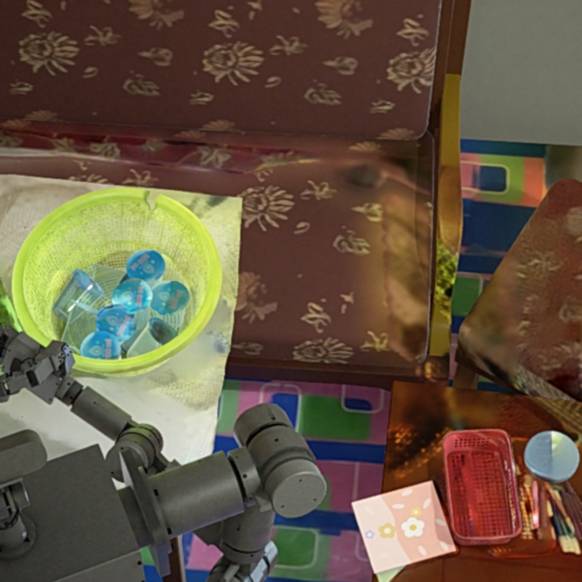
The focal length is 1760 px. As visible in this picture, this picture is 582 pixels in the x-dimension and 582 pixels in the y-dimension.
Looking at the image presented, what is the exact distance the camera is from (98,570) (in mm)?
2385

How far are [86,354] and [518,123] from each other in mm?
1611

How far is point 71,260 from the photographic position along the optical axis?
314.4 centimetres

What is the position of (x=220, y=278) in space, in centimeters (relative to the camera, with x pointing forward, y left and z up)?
(300.7, 12.0, 2.1)

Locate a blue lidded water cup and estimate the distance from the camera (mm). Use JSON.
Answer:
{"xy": [75, 290], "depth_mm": 3113}

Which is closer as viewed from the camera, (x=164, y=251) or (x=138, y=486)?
(x=138, y=486)

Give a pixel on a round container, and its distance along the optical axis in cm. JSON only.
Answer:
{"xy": [558, 457], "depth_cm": 341.3}

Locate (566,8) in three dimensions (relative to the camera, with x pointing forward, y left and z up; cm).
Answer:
(387.2, -60.7, 62.1)

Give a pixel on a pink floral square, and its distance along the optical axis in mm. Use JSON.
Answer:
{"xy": [381, 523], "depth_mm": 3412}

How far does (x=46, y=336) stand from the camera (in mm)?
2949

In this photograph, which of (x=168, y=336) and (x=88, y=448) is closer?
(x=88, y=448)

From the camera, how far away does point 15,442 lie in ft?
7.442

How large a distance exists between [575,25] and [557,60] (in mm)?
130

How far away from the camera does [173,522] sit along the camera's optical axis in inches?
97.63

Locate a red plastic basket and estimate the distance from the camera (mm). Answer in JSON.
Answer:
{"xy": [476, 507], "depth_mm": 3436}

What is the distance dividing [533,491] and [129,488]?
1191mm

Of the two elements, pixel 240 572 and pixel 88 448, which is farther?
pixel 240 572

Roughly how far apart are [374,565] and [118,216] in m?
0.840

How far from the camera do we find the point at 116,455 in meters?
2.751

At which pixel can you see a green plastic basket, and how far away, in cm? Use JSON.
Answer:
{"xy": [209, 255], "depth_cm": 302.4}

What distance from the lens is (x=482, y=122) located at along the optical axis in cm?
426.4

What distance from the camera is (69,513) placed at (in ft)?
7.912
